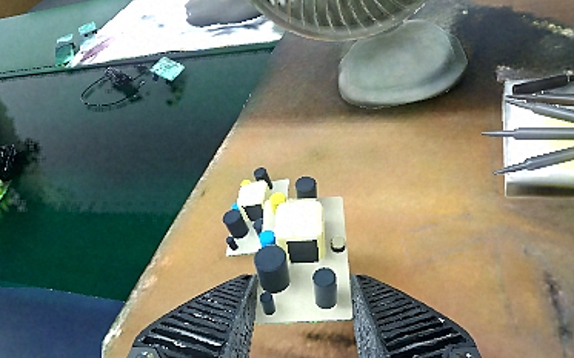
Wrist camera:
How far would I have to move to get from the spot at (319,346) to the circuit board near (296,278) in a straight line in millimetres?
55
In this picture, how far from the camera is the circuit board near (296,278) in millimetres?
159
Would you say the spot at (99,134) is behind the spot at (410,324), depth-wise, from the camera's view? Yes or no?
Yes.
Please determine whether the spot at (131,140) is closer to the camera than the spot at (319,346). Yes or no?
No.
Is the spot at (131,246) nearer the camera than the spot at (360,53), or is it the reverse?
spot at (360,53)
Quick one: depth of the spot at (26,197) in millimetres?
554
